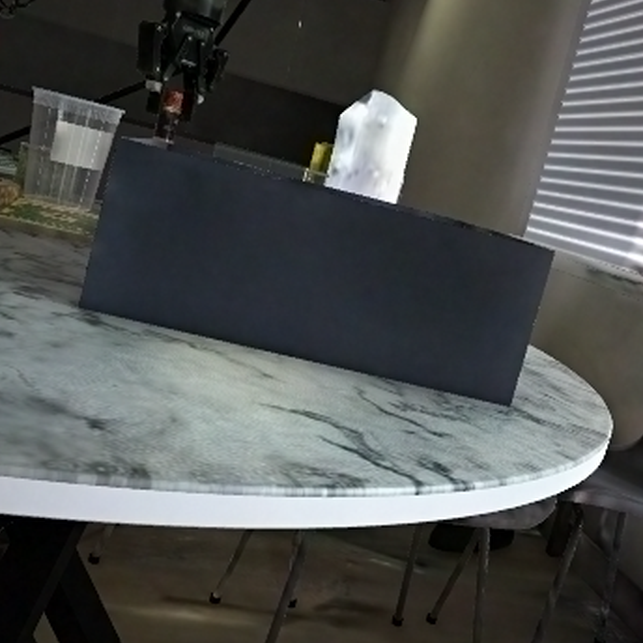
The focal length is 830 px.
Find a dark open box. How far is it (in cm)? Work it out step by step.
Location: (473, 296)
Endpoints: (97, 219), (534, 325)
Apparent size = sqrt((534 - 97)^2 + (325 - 219)^2) = 450 px
Physical size: about 30.6 cm
Distance = focal length * physical size / apparent size = 830 * 30.6 / 450 = 56.4 cm
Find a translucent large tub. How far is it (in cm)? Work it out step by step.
Location: (58, 159)
Endpoints: (30, 142), (106, 161)
Apparent size = sqrt((106 - 30)^2 + (161 - 142)^2) = 78 px
Physical size: about 9.5 cm
Distance = focal length * physical size / apparent size = 830 * 9.5 / 78 = 101.1 cm
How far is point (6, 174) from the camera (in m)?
1.367
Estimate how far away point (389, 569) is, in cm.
199.2
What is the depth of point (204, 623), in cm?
156.8
